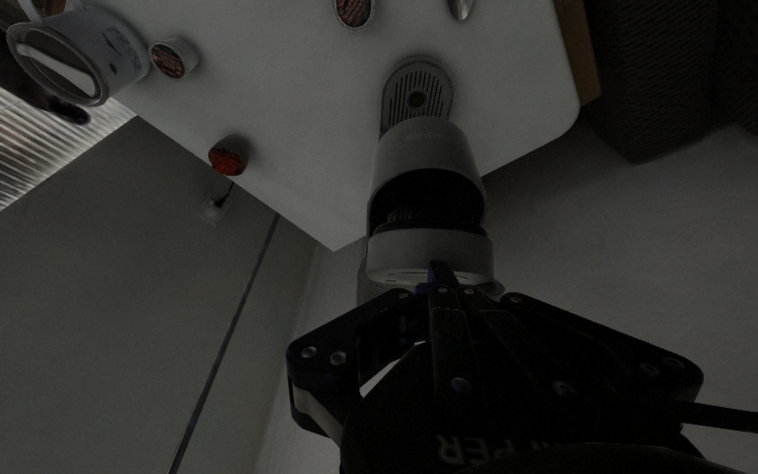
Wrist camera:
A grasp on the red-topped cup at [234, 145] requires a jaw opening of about 8.0 cm.
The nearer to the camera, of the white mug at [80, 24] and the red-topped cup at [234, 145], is the white mug.
